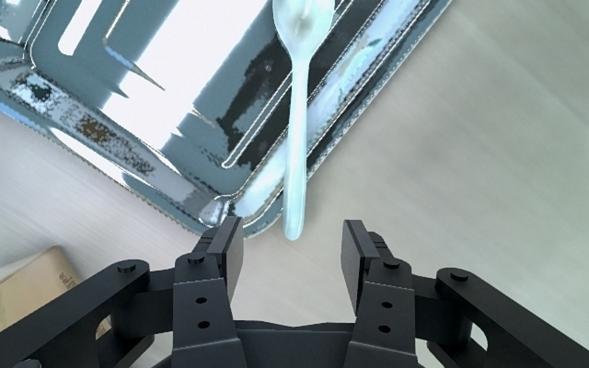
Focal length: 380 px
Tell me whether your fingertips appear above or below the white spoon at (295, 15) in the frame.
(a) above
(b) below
(b)
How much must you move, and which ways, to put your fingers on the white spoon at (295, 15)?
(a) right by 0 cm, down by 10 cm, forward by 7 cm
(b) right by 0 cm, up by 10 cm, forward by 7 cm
(b)
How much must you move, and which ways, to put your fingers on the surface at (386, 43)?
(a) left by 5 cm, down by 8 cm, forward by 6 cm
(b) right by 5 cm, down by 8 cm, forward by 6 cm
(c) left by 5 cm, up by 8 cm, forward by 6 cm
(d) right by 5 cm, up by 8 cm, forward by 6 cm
(d)
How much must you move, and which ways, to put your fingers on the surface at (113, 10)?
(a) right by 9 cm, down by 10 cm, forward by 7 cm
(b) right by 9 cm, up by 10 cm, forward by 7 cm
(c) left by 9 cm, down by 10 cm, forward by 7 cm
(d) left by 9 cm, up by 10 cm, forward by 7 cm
(d)
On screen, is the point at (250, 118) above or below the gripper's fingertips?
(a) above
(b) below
(a)
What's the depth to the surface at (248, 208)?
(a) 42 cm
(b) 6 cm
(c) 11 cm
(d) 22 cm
(d)
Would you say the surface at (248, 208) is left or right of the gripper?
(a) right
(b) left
(b)
